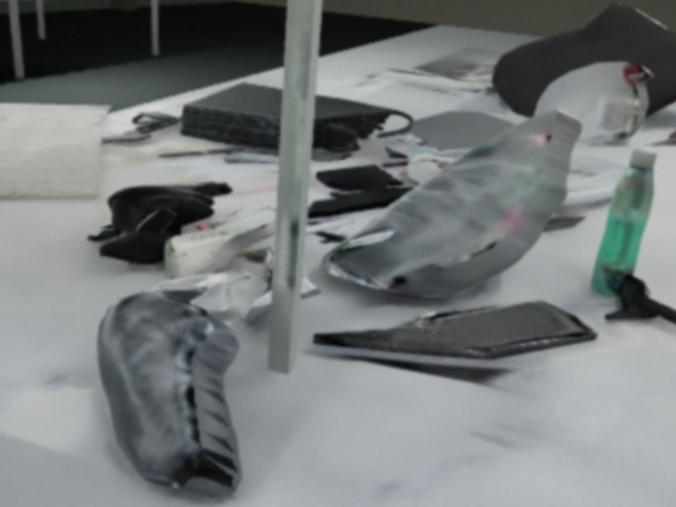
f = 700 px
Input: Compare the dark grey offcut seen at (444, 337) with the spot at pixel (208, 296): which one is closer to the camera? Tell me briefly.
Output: Closer: the spot at pixel (208, 296)
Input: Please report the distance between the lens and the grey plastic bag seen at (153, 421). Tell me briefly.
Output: 599 millimetres.
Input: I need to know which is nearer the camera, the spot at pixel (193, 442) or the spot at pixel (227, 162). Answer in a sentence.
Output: I'd say the spot at pixel (193, 442).
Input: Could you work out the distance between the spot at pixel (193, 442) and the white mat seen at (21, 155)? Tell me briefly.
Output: Around 1043 millimetres.
